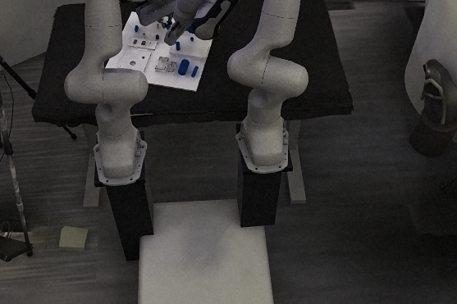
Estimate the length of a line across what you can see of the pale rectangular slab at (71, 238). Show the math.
Real size ≈ 12.1 cm
Edges: (59, 237), (86, 241)
Size in pixels = √((86 − 59)² + (241 − 237)²) = 27 px
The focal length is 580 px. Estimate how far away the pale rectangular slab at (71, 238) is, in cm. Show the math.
Distance from the camera = focal length × real size / size in pixels = 580 × 12.1 / 27 = 259.9 cm
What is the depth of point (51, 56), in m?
2.375
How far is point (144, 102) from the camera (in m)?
2.198
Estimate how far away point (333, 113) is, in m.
2.175
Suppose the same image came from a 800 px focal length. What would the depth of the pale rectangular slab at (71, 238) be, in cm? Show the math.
Distance from the camera = focal length × real size / size in pixels = 800 × 12.1 / 27 = 358.5 cm
